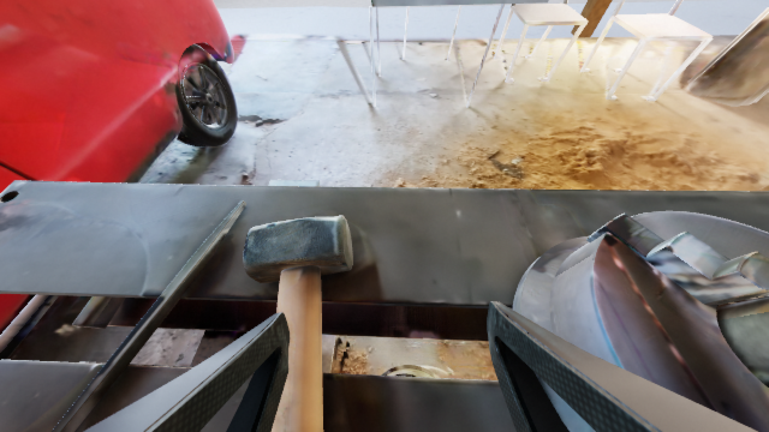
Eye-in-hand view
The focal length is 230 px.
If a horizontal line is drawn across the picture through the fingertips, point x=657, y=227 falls above it.
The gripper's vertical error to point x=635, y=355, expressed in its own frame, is 4 cm down.
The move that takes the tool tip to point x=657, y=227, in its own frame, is 19 cm to the right, 1 cm up and 7 cm forward.
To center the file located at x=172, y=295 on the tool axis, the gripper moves 19 cm to the left and 7 cm down.
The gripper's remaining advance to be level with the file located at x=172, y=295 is 10 cm.
